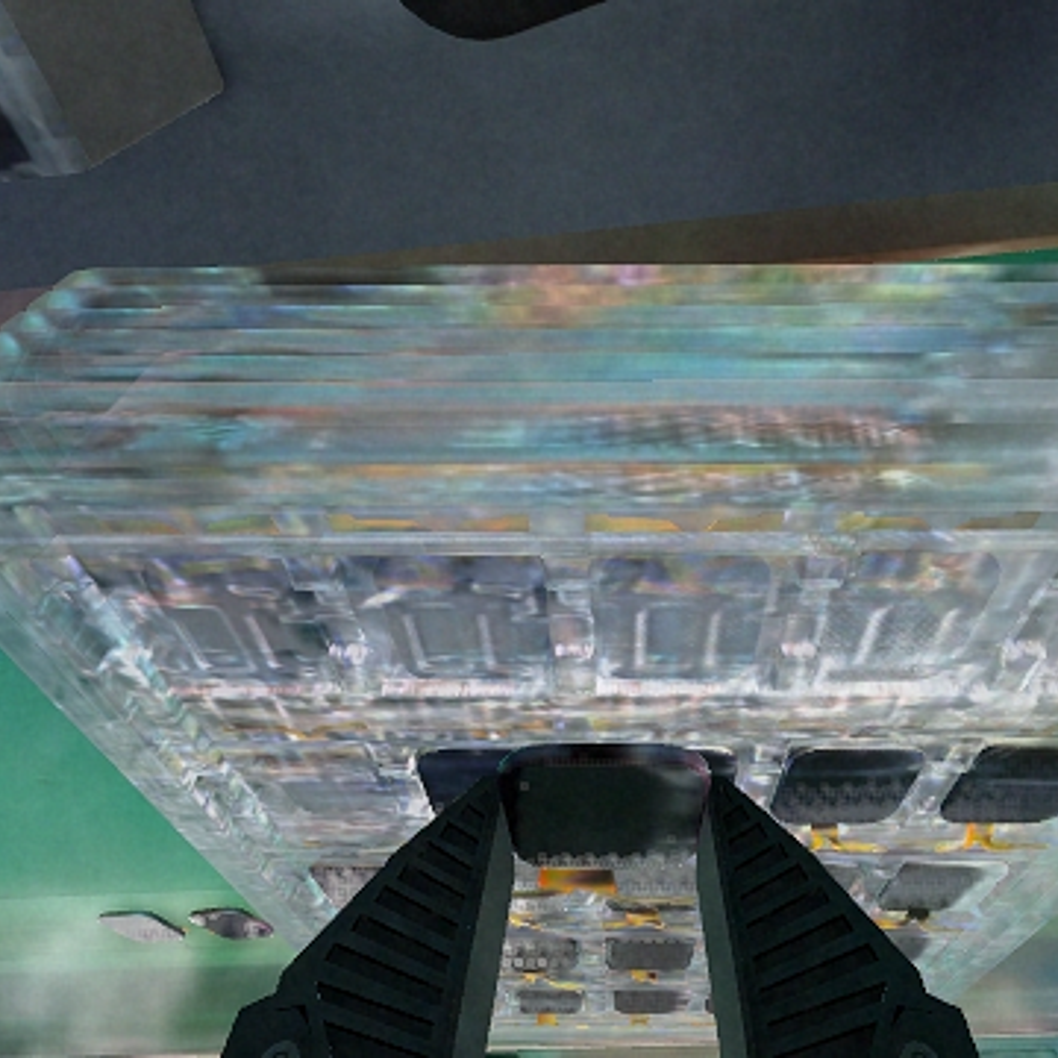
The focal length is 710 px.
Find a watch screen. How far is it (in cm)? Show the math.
Position in the image: (653, 806)
Edge pixels: (508, 824), (701, 824)
Apparent span = 701 - 508 = 193 px
Real span ≈ 3.6 cm
Depth = focal length * real span / apparent span = 710 * 3.6 / 193 = 13.2 cm
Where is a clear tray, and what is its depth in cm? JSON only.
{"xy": [80, 530], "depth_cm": 11.9}
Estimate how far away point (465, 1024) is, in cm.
9.7
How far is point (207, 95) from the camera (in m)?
0.73
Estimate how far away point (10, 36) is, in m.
0.51
